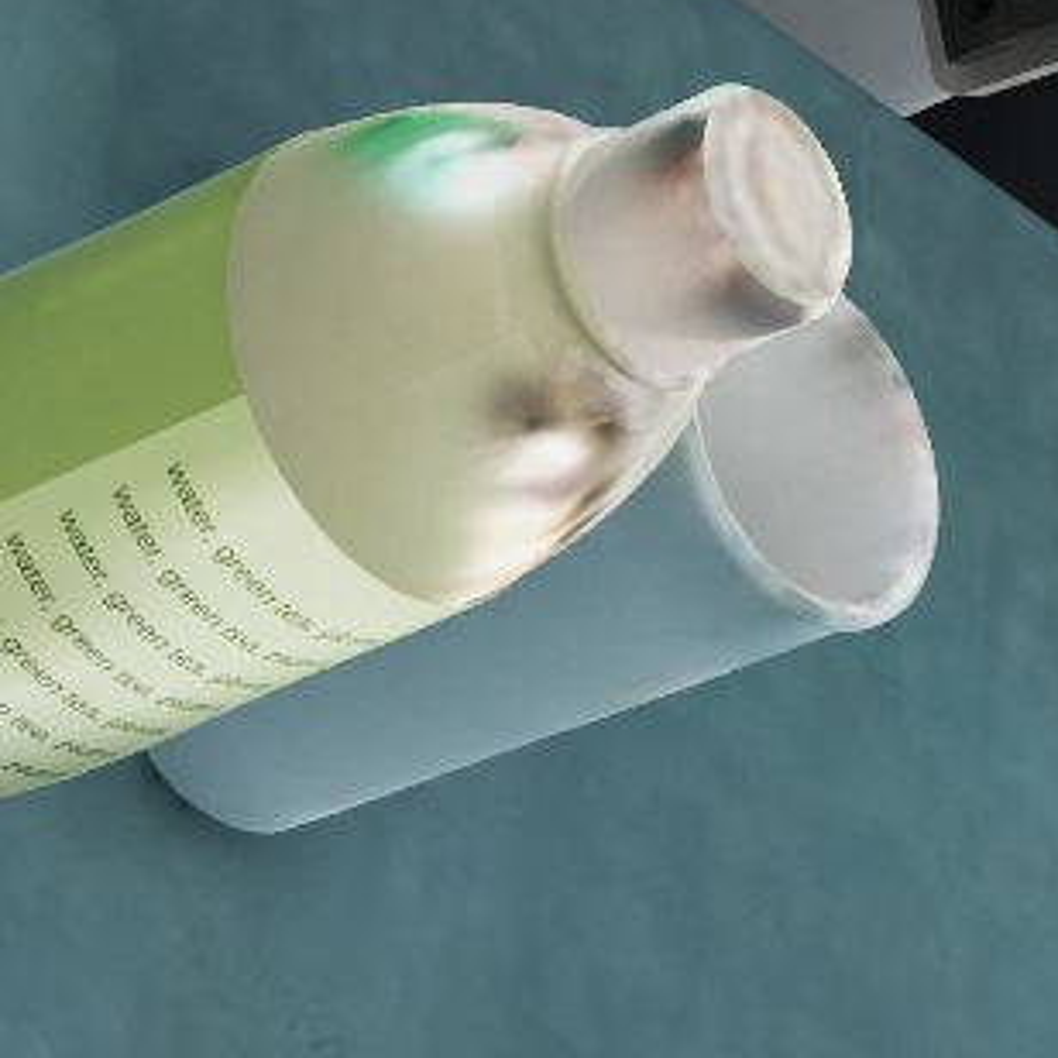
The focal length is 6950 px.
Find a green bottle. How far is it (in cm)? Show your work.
Position in the image: (403, 352)
Opposite edges: (191, 189), (391, 638)
Apparent span = sqrt((391 - 191)^2 + (638 - 189)^2) = 492 px
True span: about 6.0 cm
Distance from the camera = focal length * true span / apparent span = 6950 * 6.0 / 492 = 84.8 cm
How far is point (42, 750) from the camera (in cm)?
87.2
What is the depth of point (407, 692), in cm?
98.2
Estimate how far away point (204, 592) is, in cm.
84.2
